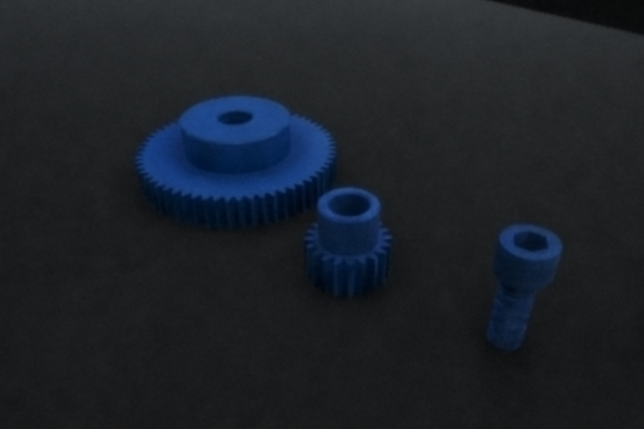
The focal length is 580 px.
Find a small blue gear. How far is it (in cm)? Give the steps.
Location: (345, 220)
Endpoints: (348, 187), (348, 297)
Size in pixels = 297 - 187 = 110 px
Physical size ≈ 2.7 cm
Distance = focal length × physical size / size in pixels = 580 × 2.7 / 110 = 14.2 cm
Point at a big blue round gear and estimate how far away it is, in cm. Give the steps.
Location: (189, 183)
Endpoints: (135, 163), (335, 163)
Size in pixels = 335 - 135 = 200 px
Physical size ≈ 6.0 cm
Distance = focal length × physical size / size in pixels = 580 × 6.0 / 200 = 17.4 cm
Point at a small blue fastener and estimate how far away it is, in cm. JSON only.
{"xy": [531, 243], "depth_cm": 12.2}
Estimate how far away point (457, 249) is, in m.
0.162
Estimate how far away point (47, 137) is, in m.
0.209
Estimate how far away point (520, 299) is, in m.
0.123
